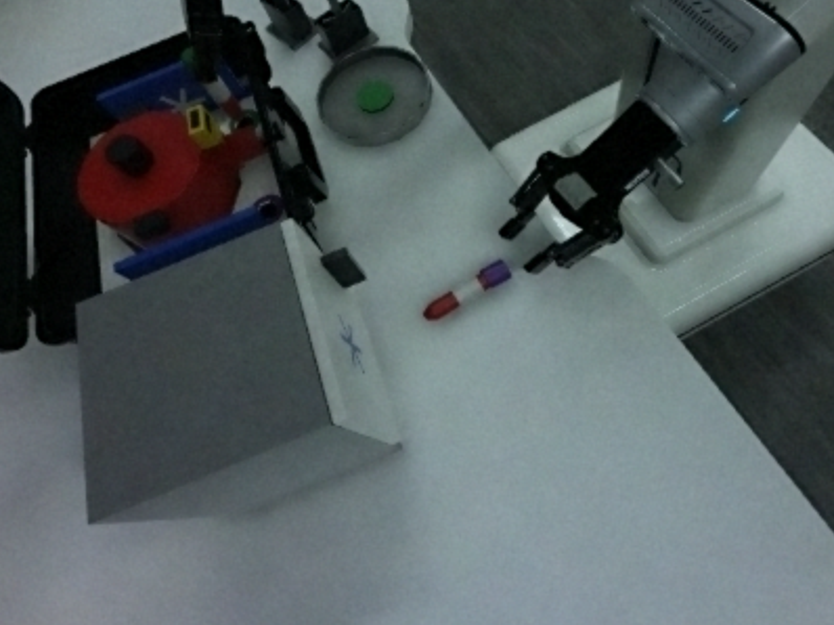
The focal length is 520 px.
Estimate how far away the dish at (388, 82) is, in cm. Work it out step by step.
Physical size ~ 12.9 cm
Opposite edges: (316, 96), (431, 96)
Size in the image = 431 - 316 = 115 px
Distance from the camera = focal length * physical size / size in the image = 520 * 12.9 / 115 = 58.3 cm
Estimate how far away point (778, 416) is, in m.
1.054
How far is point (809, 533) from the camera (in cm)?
35.9
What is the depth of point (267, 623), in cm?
38.7
